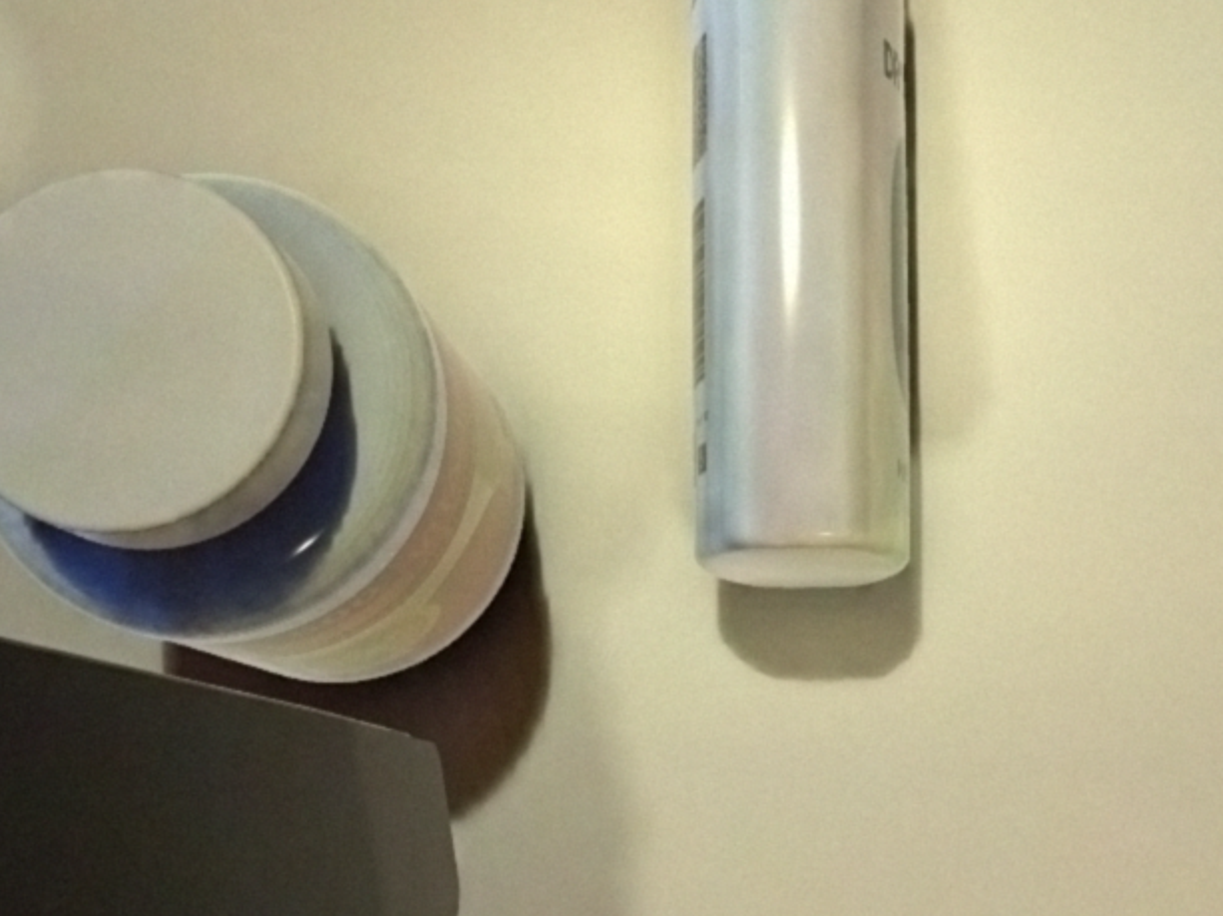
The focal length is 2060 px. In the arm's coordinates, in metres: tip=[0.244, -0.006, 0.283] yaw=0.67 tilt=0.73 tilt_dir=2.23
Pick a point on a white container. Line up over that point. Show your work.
White container: pixel (775, 44)
Where the gripper would land: (916, 838)
Gap right in the picture ~ -0.019 m
Gap up in the picture ~ 0.105 m
Picture right, in the arm's axes = (cos(yaw), sin(yaw)) = (cos(0.67), sin(0.67)) = (0.784, 0.621)
Picture up, in the arm's axes = (-sin(yaw), cos(yaw)) = (-0.621, 0.784)
Move = gap right * picture right + gap up * picture up = -0.019 * (0.784, 0.621) + 0.105 * (-0.621, 0.784) = (-0.080, 0.071) m
New position = tip + move = (0.244, -0.006) + (-0.080, 0.071) = (0.164, 0.065) m
Distance to move = sqrt((-0.080)**2 + 0.071**2) = 0.107 m
Lined up before moving (within 0.02 m)? 0.107 >= 0.02, so no
